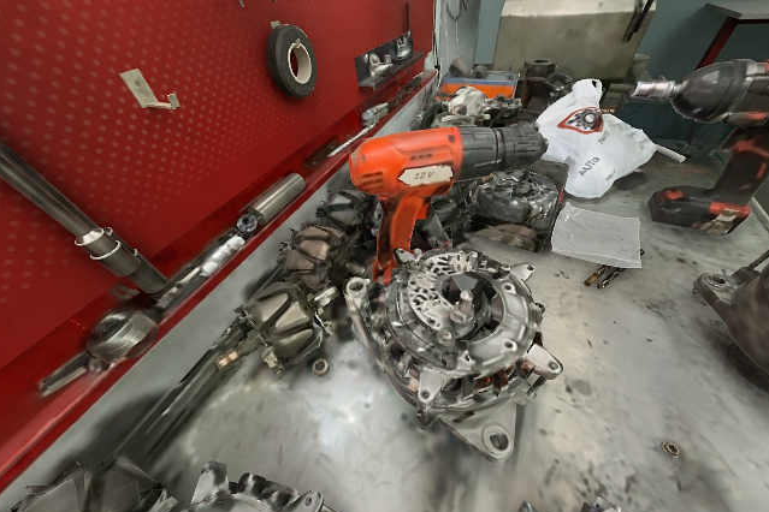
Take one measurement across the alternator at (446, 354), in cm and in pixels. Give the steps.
Actual size ≈ 13.0 cm
Edge pixels: (397, 390), (531, 294)
Size in the image = √((531 − 397)² + (390 − 294)²) = 165 px
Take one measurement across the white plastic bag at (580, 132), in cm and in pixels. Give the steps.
Actual size ≈ 20.3 cm
Edge pixels: (554, 102), (618, 177)
Size in the image = √((618 − 554)² + (177 − 102)²) = 99 px
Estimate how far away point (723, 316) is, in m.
0.268
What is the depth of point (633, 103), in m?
0.569
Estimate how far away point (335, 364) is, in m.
0.316
